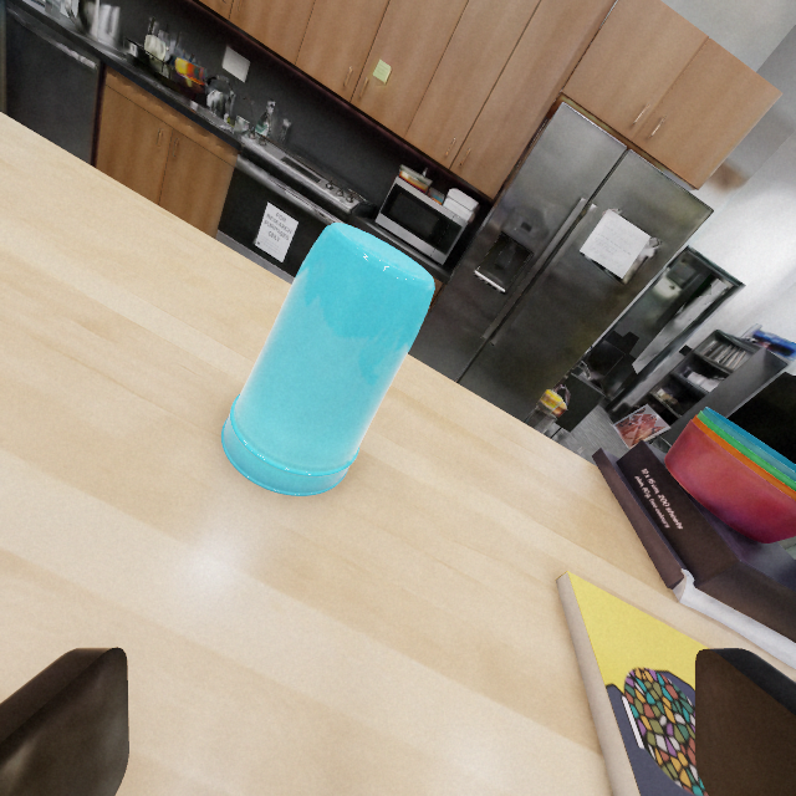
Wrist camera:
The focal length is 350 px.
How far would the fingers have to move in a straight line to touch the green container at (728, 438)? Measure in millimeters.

~364 millimeters

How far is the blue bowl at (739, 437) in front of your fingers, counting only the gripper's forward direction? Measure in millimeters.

~227 millimeters

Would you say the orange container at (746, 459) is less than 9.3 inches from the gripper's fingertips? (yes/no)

no

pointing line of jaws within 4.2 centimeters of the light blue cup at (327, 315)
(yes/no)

no

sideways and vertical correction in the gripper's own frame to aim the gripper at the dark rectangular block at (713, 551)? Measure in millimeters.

right: 246 millimeters and down: 74 millimeters

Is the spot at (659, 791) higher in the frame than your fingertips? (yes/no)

no

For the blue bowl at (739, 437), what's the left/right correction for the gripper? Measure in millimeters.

right: 282 millimeters

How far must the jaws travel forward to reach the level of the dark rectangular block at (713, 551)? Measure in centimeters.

~21.1 centimeters

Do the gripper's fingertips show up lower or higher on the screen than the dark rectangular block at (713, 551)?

lower

